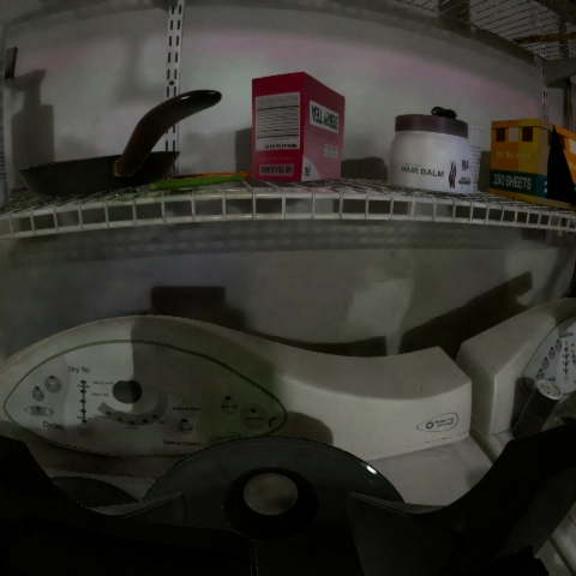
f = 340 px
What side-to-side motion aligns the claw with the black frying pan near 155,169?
11.3 centimetres to the left
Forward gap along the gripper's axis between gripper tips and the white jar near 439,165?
23.5 centimetres
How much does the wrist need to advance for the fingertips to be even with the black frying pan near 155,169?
25.1 centimetres
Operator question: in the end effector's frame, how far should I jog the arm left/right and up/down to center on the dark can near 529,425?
35.3 centimetres to the right, 14.4 centimetres down
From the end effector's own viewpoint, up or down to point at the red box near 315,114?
up
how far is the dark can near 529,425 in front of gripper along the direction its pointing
17.3 centimetres
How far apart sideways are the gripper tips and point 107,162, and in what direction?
14.5 centimetres to the left
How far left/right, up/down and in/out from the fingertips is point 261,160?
0.3 centimetres to the left, 17.0 centimetres up, 29.9 centimetres forward
